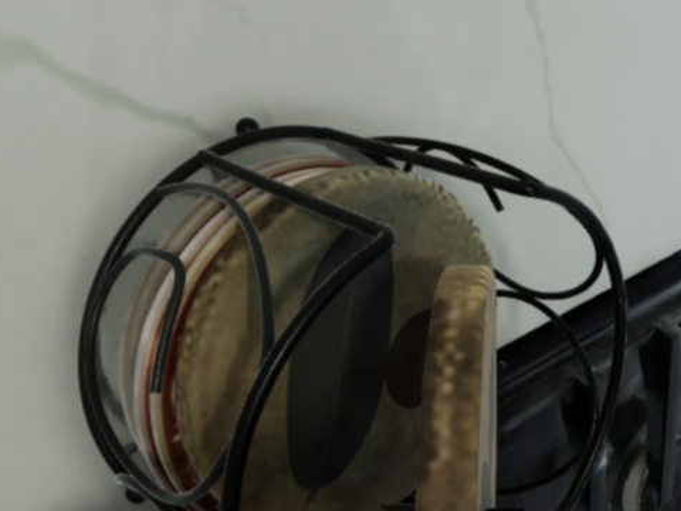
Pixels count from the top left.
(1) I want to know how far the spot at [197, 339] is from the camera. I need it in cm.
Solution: 19.1
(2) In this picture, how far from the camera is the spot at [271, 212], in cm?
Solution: 19.8
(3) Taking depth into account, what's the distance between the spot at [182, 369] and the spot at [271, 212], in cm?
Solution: 4.0
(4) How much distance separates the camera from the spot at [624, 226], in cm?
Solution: 35.5
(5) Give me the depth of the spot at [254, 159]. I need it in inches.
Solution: 9.2
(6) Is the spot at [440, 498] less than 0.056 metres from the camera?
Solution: Nope
